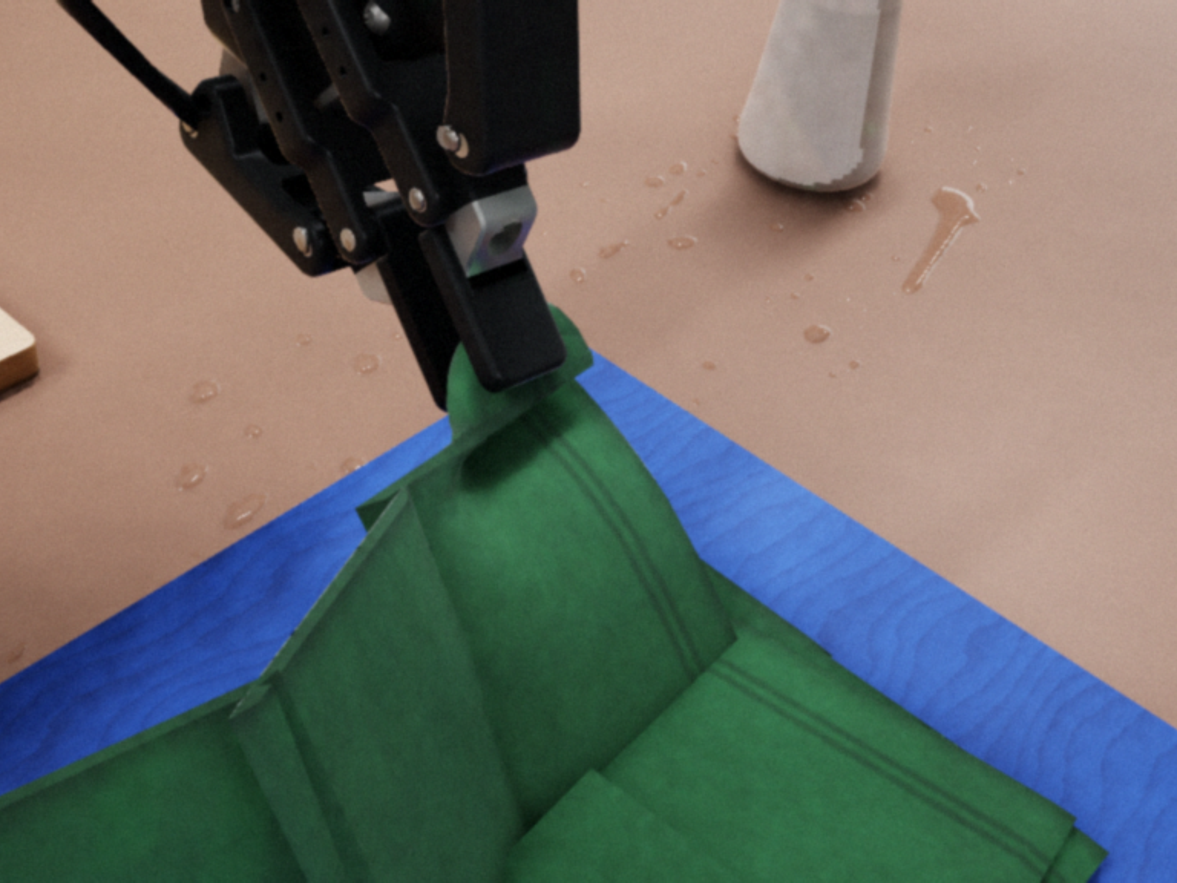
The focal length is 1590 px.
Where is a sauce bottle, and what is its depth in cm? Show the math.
Location: (820, 94)
Edge pixels: (752, 83), (891, 99)
Apparent size = √((891 - 752)² + (99 - 83)²) = 140 px
Real size ≈ 6.4 cm
Depth = focal length × real size / apparent size = 1590 × 6.4 / 140 = 72.7 cm
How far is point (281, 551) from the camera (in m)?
0.393
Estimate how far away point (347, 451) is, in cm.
57.9
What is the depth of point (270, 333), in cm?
62.5
